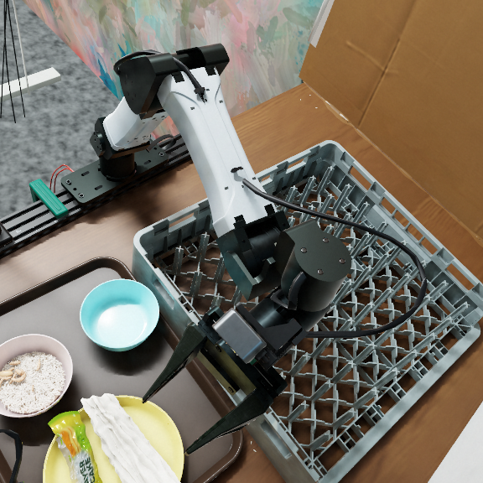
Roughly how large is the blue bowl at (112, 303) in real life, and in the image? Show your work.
Actual size ≈ 11.7 cm
Edges: (92, 341), (146, 286)
Size in the image = √((146 - 92)² + (341 - 286)²) = 77 px
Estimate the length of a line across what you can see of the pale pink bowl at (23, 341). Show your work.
Actual size ≈ 11.6 cm
Edges: (25, 334), (25, 417)
Size in the image = 417 - 334 = 83 px
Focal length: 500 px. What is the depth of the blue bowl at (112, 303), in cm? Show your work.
Depth = focal length × actual size / size in the image = 500 × 11.7 / 77 = 76.0 cm
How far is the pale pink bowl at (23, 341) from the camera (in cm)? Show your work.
Depth = focal length × actual size / size in the image = 500 × 11.6 / 83 = 69.9 cm
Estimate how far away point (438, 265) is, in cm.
97.8
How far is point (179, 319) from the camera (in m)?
0.785
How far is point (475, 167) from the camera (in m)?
1.061
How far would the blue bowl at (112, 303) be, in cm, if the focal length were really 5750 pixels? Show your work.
Depth = focal length × actual size / size in the image = 5750 × 11.7 / 77 = 873.7 cm
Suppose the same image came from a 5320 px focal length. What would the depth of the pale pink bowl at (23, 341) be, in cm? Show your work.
Depth = focal length × actual size / size in the image = 5320 × 11.6 / 83 = 743.5 cm
